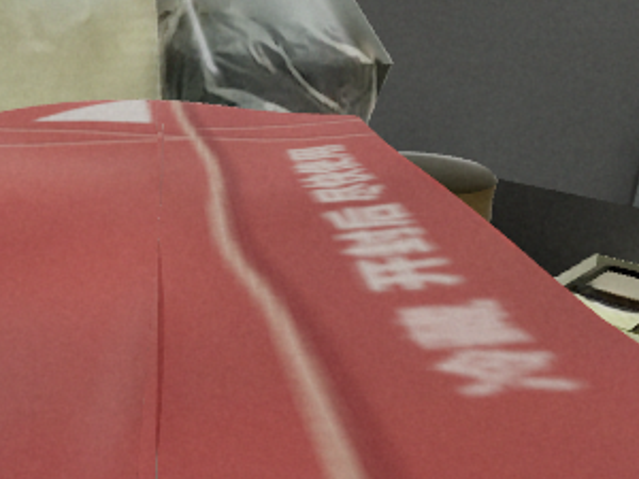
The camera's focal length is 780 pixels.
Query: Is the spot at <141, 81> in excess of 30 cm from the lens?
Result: Yes.
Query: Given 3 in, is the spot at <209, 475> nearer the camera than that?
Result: Yes.
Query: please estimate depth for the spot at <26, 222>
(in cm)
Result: Around 7.1 cm.
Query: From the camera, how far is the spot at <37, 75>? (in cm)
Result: Around 44.2 cm.
